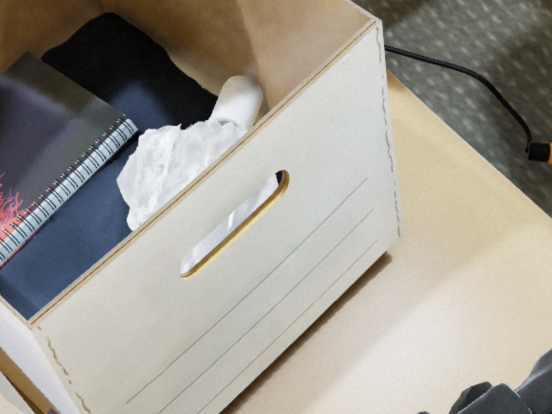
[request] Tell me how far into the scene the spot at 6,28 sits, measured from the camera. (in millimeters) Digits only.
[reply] 1182
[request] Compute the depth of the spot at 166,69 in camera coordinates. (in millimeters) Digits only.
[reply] 1184
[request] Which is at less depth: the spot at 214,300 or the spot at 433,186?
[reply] spot at 214,300
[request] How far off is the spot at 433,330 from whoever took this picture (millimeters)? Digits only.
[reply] 1081
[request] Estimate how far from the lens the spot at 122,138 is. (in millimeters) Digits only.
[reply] 1120
